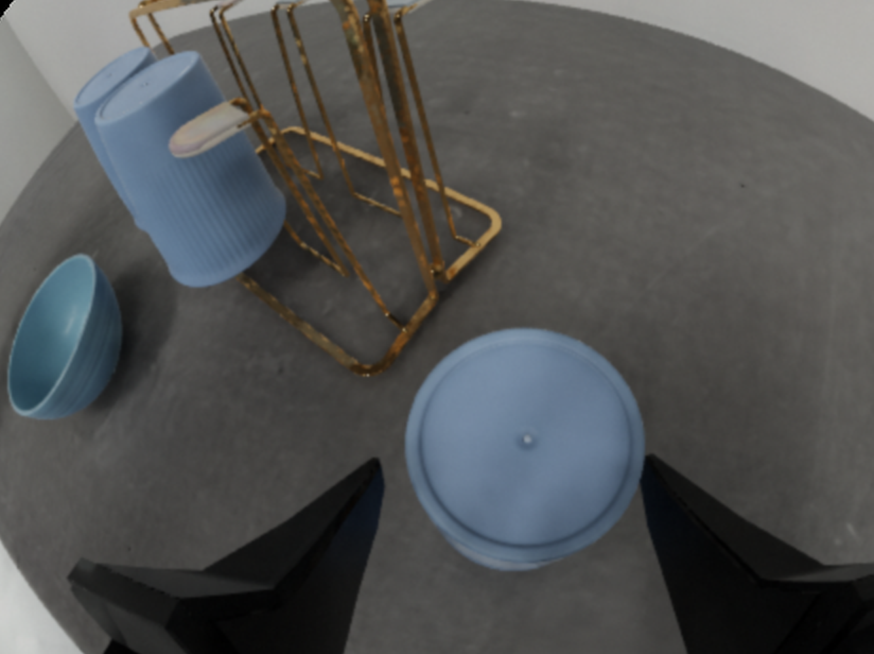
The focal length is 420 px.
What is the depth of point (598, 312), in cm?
22.9
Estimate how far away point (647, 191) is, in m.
0.263
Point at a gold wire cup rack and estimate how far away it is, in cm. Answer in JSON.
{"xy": [364, 59], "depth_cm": 9.1}
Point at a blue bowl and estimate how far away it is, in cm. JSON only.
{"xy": [74, 369], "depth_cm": 16.1}
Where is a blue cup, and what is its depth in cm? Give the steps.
Pixel: (519, 447)
Endpoints: (418, 498), (631, 392)
Span in pixels = sqrt((631 - 418)^2 + (498 - 392)^2) = 238 px
Physical span ≈ 5.6 cm
Depth = focal length * physical span / span in pixels = 420 * 5.6 / 238 = 9.9 cm
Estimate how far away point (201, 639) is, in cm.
4.1
